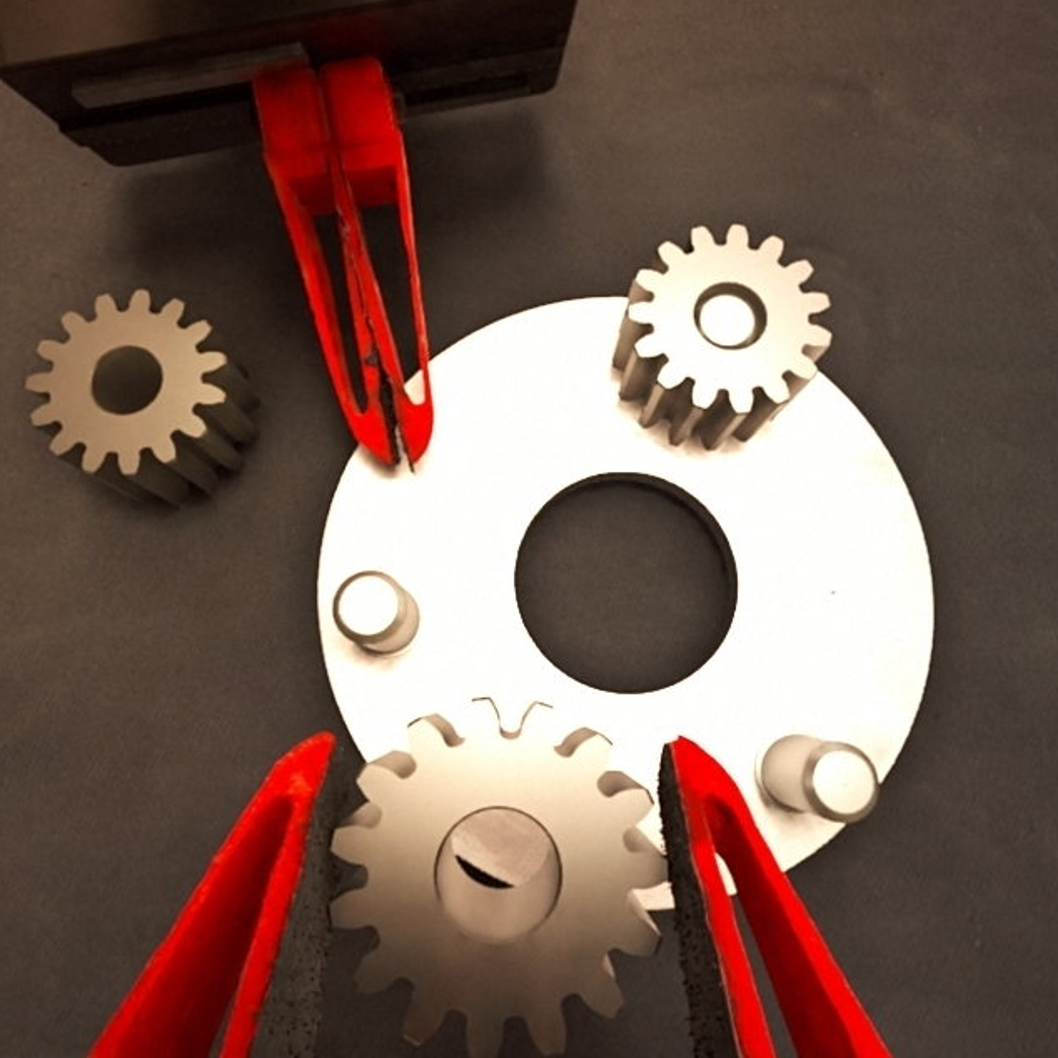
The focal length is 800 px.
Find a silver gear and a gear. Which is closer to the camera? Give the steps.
Silver gear: at (538, 921), depth ~ 9.7 cm
Gear: at (127, 394), depth ~ 18.4 cm
Depths: 9.7 < 18.4
Closer: silver gear
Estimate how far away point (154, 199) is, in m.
0.206
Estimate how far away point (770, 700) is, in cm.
17.3
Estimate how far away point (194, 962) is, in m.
0.083
